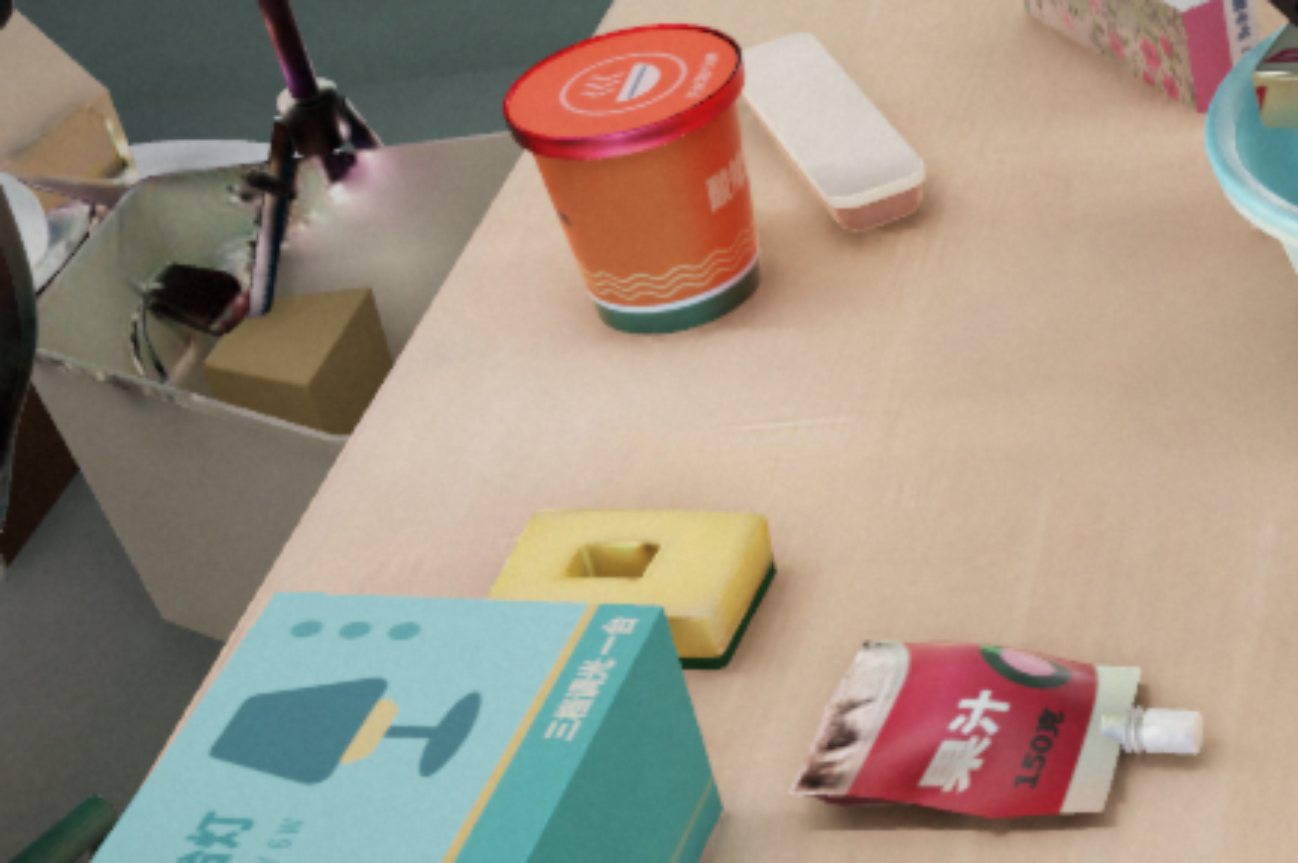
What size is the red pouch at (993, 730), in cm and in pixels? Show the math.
Physical size ≈ 11.4 cm
Edge pixels: (822, 717), (1142, 742)
Size in pixels = √((1142 − 822)² + (742 − 717)²) = 321 px
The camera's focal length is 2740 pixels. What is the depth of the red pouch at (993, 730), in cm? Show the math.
Distance from the camera = focal length × physical size / size in pixels = 2740 × 11.4 / 321 = 97.3 cm
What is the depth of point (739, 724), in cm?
100.6
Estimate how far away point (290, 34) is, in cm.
237.6
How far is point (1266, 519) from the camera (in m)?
1.055
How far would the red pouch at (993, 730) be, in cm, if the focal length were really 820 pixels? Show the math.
Distance from the camera = focal length × physical size / size in pixels = 820 × 11.4 / 321 = 29.1 cm
